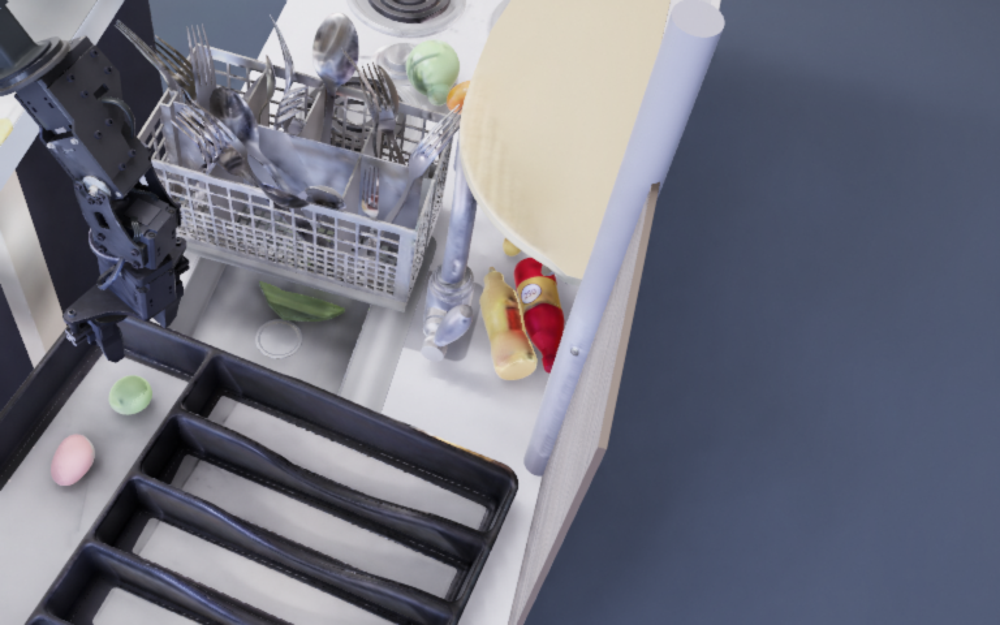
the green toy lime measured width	3.3cm
